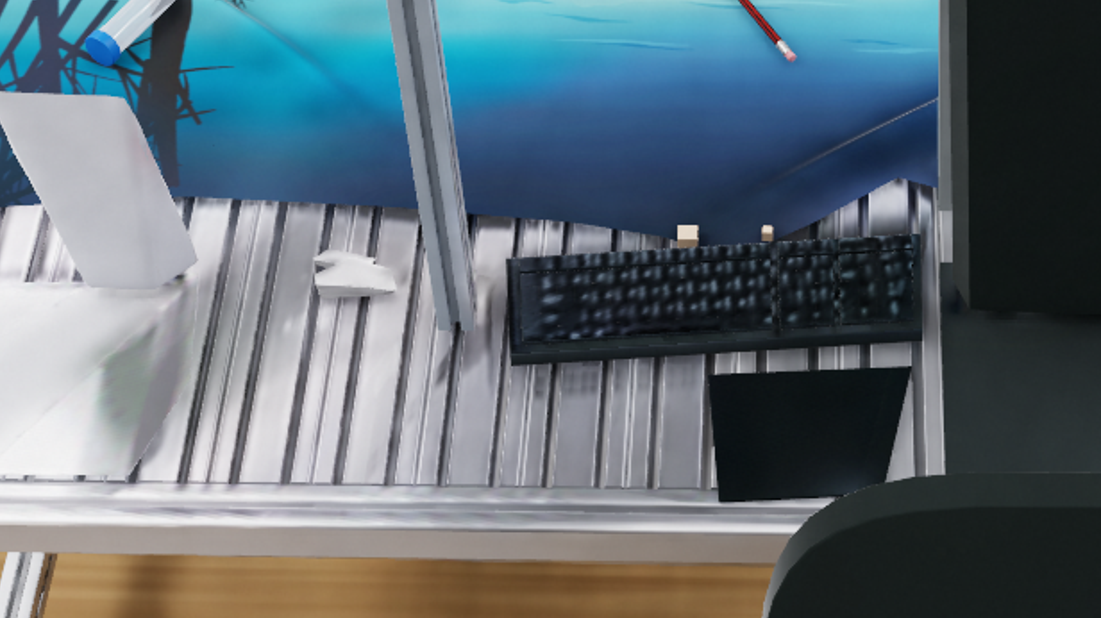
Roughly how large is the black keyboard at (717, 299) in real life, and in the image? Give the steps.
Actual size ≈ 32.5 cm
Endpoints: (507, 312), (921, 287)
Size in the image = √((921 - 507)² + (312 - 287)²) = 415 px
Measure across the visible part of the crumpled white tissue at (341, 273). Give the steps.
Actual size ≈ 6.2 cm
Endpoints: (314, 275), (391, 270)
Size in the image = √((391 - 314)² + (275 - 270)²) = 77 px
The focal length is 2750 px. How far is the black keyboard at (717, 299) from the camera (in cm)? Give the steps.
Distance from the camera = focal length × actual size / size in the image = 2750 × 32.5 / 415 = 215.4 cm
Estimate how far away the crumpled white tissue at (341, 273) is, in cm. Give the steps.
Distance from the camera = focal length × actual size / size in the image = 2750 × 6.2 / 77 = 221.4 cm
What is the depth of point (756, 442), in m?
2.09
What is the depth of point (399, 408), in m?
2.15
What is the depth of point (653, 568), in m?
2.93
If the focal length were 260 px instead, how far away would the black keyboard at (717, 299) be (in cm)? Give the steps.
Distance from the camera = focal length × actual size / size in the image = 260 × 32.5 / 415 = 20.4 cm
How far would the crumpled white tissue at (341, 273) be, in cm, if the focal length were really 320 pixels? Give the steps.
Distance from the camera = focal length × actual size / size in the image = 320 × 6.2 / 77 = 25.8 cm
